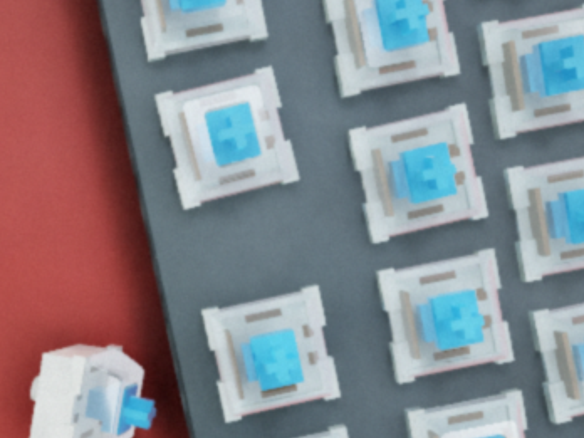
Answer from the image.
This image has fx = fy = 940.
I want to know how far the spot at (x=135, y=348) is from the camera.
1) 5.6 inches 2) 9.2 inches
1) 5.6 inches
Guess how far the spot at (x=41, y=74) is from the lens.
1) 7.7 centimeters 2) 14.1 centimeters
2) 14.1 centimeters
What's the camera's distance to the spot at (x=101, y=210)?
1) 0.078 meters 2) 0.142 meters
2) 0.142 meters
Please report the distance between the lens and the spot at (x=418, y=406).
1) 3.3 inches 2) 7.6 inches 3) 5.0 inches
3) 5.0 inches
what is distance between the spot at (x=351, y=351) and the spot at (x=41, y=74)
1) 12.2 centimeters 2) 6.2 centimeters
2) 6.2 centimeters
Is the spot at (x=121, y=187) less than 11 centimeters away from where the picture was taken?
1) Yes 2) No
2) No
